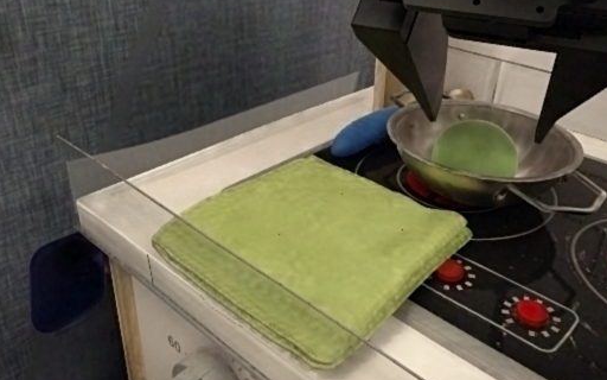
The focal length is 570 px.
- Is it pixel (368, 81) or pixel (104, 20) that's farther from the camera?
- pixel (368, 81)
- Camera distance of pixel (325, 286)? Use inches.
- 8.7 inches
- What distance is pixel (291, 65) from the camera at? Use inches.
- 19.4 inches
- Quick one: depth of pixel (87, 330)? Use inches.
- 17.2 inches
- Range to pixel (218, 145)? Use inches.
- 13.8 inches
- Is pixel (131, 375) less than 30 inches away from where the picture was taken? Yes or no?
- yes
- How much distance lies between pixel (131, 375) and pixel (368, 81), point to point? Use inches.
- 14.4 inches
